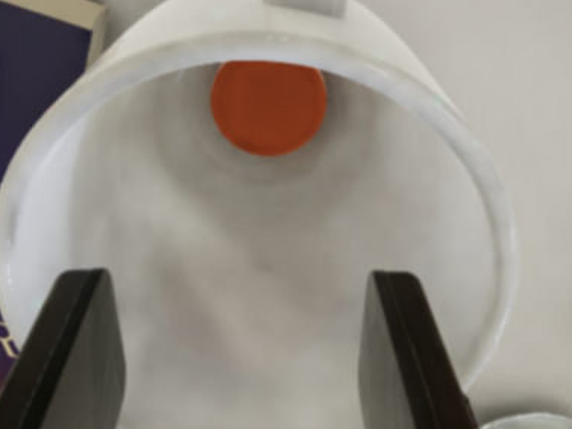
### What's the straight distance from the spot at pixel (551, 400) over to the spot at pixel (229, 76)?
(A) 33.3 cm
(B) 18.1 cm
B

### What's the straight distance from the spot at pixel (351, 65) over to the spot at pixel (502, 388)?
(A) 10.5 cm
(B) 20.0 cm
B

### What's the straight distance from the spot at pixel (94, 414) over to the spot at pixel (518, 335)?
(A) 12.3 cm
(B) 30.0 cm
(C) 19.2 cm
C

